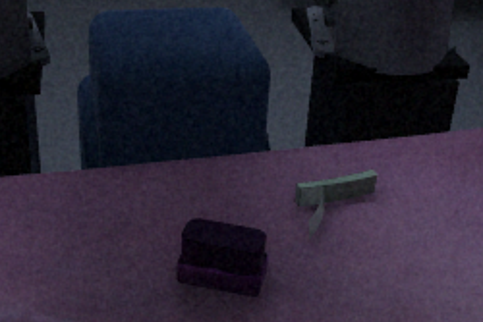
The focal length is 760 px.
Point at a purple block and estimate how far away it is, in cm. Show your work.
Position in the image: (207, 265)
Edges: (181, 249), (266, 264)
Apparent size = sqrt((266 - 181)**2 + (264 - 249)**2) = 86 px
Actual size ~ 6.2 cm
Distance from the camera = focal length * actual size / apparent size = 760 * 6.2 / 86 = 54.8 cm
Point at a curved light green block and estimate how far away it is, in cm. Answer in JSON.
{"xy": [366, 184], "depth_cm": 67.5}
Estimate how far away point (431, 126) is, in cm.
93.7
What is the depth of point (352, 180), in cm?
66.6
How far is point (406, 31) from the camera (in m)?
0.878
